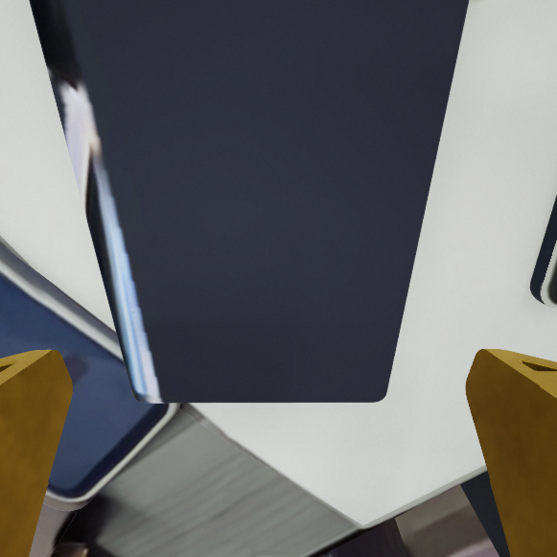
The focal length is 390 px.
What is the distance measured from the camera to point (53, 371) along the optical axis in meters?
0.086

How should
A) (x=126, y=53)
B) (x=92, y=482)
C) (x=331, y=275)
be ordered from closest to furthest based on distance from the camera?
(x=126, y=53) → (x=331, y=275) → (x=92, y=482)

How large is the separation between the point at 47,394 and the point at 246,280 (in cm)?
5.4

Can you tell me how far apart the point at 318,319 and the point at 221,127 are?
5.7 centimetres

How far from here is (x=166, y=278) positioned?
0.106 m

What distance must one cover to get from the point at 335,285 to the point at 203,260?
3.7 centimetres

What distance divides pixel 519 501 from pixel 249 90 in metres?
0.102

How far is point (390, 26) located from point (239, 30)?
33mm

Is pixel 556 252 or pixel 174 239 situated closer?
pixel 174 239

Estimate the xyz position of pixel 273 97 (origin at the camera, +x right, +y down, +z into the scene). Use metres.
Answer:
(-0.001, -0.041, 0.091)

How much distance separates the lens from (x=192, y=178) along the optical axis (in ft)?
0.317

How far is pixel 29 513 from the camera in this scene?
0.248 ft

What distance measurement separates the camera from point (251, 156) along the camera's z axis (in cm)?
9.5

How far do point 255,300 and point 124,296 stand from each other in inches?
1.43

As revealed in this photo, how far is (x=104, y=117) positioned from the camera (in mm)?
91

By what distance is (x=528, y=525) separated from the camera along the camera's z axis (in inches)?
2.83

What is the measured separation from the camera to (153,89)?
89 millimetres

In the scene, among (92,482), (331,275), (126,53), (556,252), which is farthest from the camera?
(92,482)

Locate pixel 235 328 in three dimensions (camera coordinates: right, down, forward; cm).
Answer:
(-1.3, 1.5, 11.3)

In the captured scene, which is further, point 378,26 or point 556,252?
point 556,252

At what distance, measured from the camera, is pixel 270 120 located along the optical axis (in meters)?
0.093

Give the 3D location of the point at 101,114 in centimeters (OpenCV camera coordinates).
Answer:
(-4.1, -3.8, 9.1)

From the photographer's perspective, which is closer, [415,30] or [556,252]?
[415,30]
